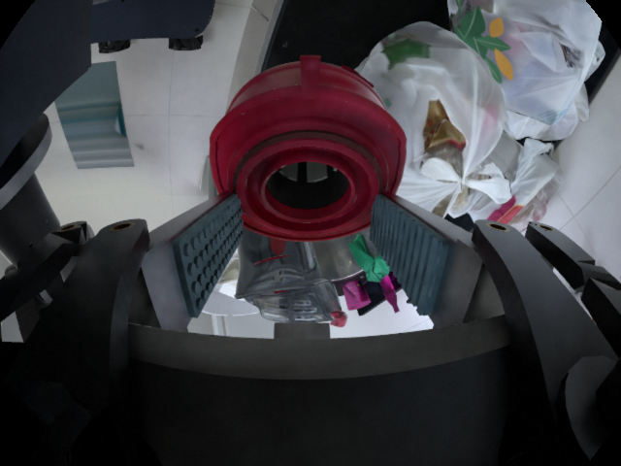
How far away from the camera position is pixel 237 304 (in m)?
0.716

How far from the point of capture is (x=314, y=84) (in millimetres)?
66

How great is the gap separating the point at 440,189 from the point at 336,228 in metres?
0.139

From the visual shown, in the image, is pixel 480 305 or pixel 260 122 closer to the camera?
pixel 480 305

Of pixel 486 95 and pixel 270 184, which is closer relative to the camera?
pixel 270 184

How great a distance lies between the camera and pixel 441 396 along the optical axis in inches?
0.59

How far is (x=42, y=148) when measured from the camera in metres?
0.117

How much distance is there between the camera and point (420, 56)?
160 mm

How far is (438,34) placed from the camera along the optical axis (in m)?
0.169

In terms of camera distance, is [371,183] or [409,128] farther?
[409,128]

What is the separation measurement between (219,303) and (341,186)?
2.198 feet

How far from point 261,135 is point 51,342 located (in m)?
0.081

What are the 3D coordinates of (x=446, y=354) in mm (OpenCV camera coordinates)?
(13, 12, 20)

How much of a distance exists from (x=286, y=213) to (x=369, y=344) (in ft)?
0.328

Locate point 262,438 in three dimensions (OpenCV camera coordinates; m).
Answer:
(-0.003, 0.014, 0.013)

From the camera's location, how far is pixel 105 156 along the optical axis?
3.316 ft

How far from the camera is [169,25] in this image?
501 mm
